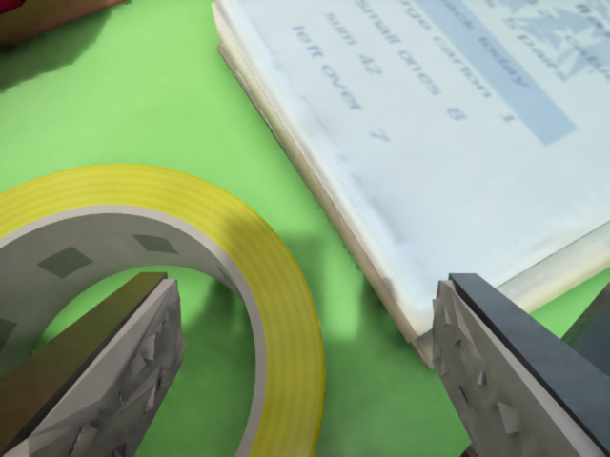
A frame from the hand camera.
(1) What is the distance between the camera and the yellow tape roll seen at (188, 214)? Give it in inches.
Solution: The depth is 4.4in.
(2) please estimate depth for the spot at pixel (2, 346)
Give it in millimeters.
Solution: Estimated at 125mm.
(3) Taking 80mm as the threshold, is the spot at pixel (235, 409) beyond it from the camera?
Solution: Yes
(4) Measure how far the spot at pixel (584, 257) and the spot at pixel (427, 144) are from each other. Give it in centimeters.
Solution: My estimate is 6.7cm.
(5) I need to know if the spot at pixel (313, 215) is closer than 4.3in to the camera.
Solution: No
